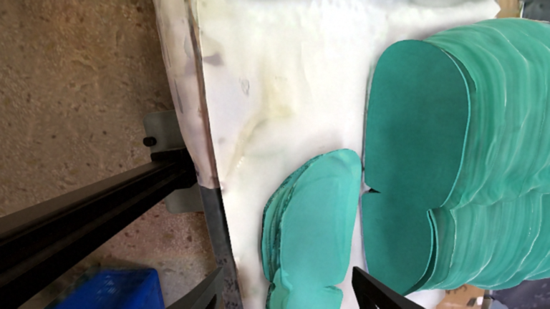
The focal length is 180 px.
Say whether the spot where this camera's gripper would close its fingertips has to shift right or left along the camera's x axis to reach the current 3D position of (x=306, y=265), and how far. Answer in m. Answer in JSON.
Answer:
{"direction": "right", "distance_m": 0.023}

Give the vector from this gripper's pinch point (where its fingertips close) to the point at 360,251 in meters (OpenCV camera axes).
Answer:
(0.089, 0.030, 0.083)

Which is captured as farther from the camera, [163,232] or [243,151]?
[163,232]

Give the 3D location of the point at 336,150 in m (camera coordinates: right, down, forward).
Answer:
(0.057, -0.004, 0.162)

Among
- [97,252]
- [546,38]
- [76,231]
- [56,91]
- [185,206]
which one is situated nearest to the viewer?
[546,38]

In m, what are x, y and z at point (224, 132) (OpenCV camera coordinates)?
(-0.048, -0.021, 0.170)

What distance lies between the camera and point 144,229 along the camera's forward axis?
3.452 feet

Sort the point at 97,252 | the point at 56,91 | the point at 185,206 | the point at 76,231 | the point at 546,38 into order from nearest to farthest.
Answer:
1. the point at 546,38
2. the point at 76,231
3. the point at 185,206
4. the point at 56,91
5. the point at 97,252

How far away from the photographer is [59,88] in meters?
0.884

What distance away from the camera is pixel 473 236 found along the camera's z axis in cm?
15.0

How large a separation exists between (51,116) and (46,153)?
20.7cm

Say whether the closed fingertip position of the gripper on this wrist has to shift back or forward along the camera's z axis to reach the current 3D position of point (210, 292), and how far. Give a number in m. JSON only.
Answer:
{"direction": "back", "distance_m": 0.023}

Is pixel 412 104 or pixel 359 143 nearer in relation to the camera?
pixel 412 104

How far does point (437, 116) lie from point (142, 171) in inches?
24.87

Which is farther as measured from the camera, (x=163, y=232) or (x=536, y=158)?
(x=163, y=232)

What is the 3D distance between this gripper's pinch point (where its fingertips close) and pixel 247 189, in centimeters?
8.5

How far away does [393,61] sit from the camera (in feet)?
0.488

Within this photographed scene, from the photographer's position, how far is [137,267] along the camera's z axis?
1.106 meters

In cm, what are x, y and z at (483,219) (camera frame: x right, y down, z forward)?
(17.3, 5.5, 14.8)

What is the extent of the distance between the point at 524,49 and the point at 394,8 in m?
0.094

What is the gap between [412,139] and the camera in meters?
0.147

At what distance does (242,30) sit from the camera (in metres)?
0.151

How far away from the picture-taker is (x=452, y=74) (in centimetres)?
11.8

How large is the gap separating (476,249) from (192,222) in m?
1.157

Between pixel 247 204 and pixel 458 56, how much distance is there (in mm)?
210

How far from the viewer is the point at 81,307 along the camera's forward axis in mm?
869

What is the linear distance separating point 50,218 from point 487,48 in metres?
0.561
